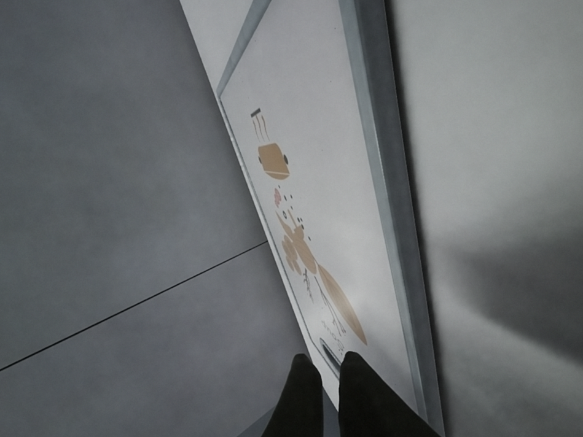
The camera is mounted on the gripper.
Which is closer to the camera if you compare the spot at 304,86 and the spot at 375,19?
the spot at 375,19
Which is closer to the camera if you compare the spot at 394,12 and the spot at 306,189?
the spot at 394,12
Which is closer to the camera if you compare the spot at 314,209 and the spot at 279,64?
the spot at 279,64
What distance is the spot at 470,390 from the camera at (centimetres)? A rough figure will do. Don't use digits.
ten centimetres
